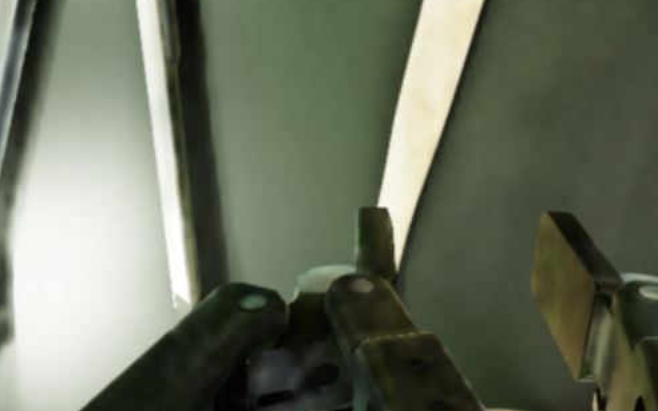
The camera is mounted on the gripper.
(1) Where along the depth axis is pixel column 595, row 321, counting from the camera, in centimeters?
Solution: 14 centimeters
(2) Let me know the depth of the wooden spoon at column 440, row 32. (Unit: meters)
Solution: 0.24 meters
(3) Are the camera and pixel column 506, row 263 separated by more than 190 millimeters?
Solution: Yes
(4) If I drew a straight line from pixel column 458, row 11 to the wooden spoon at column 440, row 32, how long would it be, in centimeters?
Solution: 1 centimeter
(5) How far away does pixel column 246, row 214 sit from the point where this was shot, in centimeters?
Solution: 28 centimeters
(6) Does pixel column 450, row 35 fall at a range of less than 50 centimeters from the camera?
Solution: Yes
